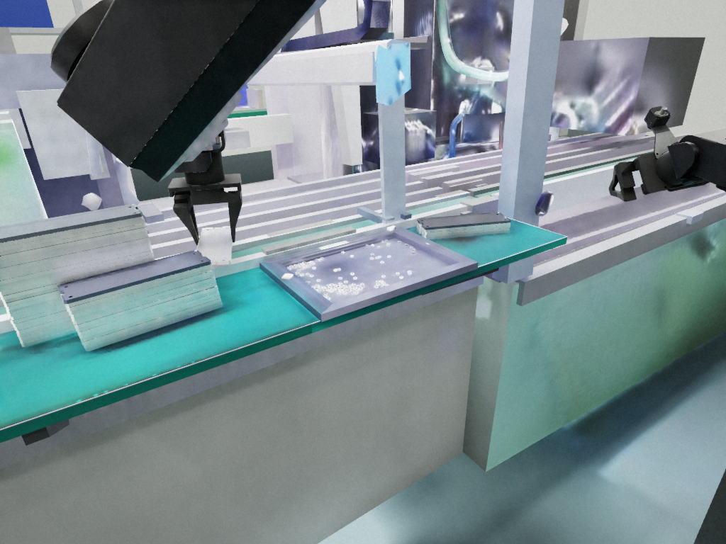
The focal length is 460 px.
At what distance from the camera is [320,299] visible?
0.613m

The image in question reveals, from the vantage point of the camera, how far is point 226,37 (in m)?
0.282

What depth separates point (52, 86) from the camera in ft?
2.463

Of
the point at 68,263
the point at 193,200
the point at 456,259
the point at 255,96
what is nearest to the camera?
the point at 68,263

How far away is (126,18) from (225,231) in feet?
1.657

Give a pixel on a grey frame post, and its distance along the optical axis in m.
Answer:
(534, 43), 0.803 m

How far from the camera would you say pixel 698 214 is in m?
1.388

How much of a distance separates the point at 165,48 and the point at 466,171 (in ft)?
3.479

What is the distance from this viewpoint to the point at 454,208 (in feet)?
3.115

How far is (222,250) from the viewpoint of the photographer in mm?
694

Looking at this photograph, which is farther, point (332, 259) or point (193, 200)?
point (332, 259)

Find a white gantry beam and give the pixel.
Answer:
(321, 64)

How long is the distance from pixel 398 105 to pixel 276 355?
19.20 inches

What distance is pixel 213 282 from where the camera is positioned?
605mm

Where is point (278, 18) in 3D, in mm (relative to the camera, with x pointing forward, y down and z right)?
(281, -155, -52)

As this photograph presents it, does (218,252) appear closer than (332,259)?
Yes

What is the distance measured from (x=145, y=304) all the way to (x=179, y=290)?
0.042 metres

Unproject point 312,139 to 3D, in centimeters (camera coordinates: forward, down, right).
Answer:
(185.9, -53.3, -20.4)

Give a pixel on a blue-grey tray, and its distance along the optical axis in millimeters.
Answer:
[444,266], 720 millimeters

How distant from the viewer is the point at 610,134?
1.857 m
